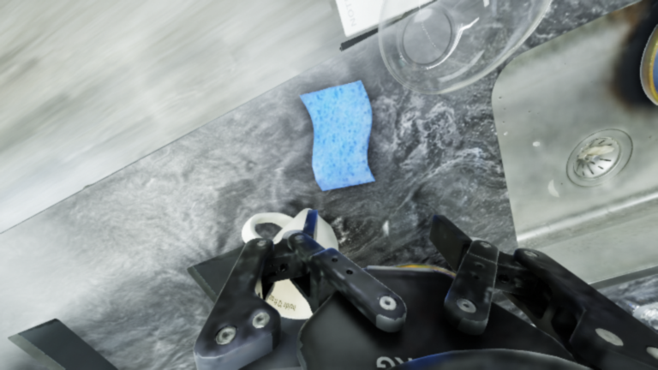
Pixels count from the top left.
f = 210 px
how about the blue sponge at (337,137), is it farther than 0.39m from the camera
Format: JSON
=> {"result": false}
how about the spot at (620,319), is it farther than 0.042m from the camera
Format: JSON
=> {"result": true}
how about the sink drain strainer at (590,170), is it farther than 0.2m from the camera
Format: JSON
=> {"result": true}
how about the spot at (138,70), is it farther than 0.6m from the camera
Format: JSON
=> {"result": true}
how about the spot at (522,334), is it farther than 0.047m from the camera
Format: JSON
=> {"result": true}
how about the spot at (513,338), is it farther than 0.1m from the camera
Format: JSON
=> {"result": false}
